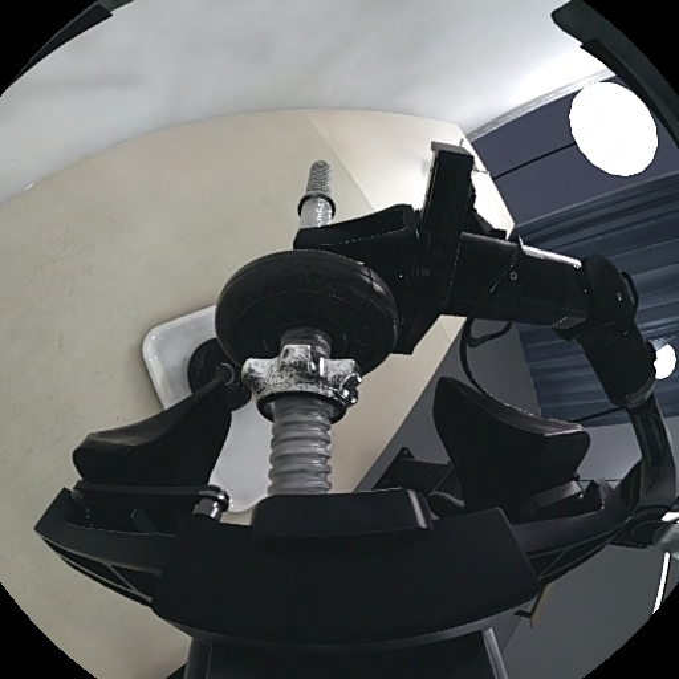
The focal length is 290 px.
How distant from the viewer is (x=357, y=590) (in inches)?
0.75

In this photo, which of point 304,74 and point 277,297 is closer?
point 277,297

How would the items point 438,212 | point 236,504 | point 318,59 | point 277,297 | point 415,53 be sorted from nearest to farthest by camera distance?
point 277,297
point 438,212
point 236,504
point 318,59
point 415,53

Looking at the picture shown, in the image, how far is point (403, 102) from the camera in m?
0.75

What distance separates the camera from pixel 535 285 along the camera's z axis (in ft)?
0.50

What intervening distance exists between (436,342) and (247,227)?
1.613 ft

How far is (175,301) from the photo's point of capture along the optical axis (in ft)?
1.09

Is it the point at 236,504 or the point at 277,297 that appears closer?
the point at 277,297

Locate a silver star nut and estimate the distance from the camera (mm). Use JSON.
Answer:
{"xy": [288, 369], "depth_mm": 105}

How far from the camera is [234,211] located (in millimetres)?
403

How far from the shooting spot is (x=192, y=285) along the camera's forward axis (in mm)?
351

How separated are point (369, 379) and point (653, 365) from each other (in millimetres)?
434

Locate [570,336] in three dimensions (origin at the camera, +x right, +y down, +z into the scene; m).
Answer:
(0.197, -0.003, 0.190)

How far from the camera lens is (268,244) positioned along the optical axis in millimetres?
433

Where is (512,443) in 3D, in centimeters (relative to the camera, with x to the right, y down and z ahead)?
(4.7, 2.8, 6.5)

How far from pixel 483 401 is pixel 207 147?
0.54 meters

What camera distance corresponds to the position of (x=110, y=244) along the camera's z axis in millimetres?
282

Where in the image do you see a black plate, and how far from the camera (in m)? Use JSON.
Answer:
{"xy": [360, 293], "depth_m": 0.114}

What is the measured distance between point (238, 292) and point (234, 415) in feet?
0.94
